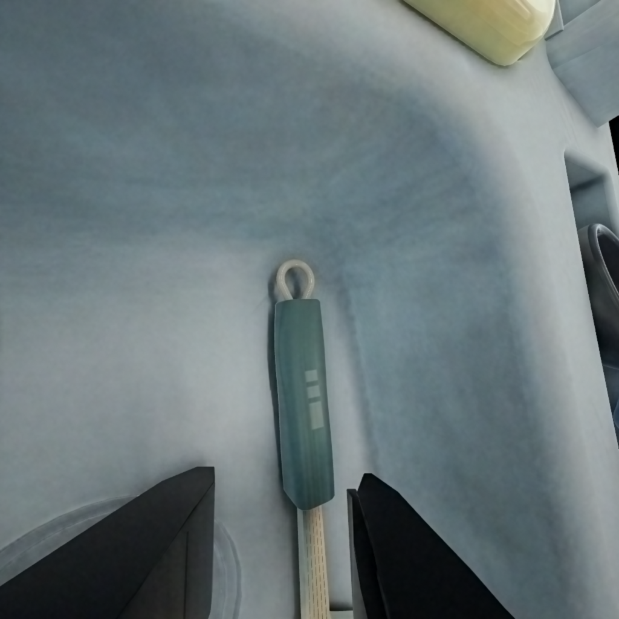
The camera sees the spatula @ (297,320) at a depth of 3.0 inches.
The direct distance between the spot at (75,323) and the spatula @ (297,320) works out to 2.1 inches.
Measured from the camera, the spot at (331,272) is 3.8 inches away.
The spot at (378,100) lies at a distance from the spot at (393,358) of about 2.5 inches.
A string stretched from the spot at (120,260) to the spot at (331,272) would measure 2.5 inches.
The spot at (120,260) lies at roughly 2.5 inches from the camera.
From where the picture was taken, the spot at (182,12) is about 1.1 inches away.
